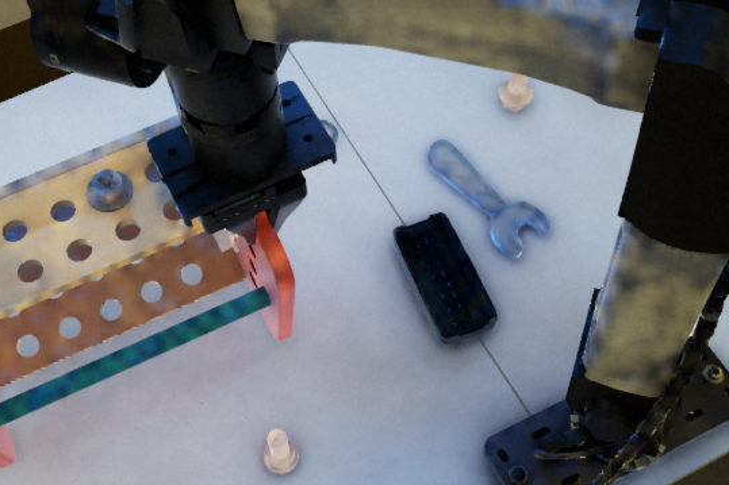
Please tell me the depth of the toy wrench at <472, 189> as seen from the camera. 877 mm.
Would the black plastic case at <433, 258> go between two walls 110 mm apart? Write 1 for yes and 0 for no. 1
Which one is farther, camera-wise: the toy hex bolt at <514, 97> or the toy bolt at <279, 461>? The toy hex bolt.
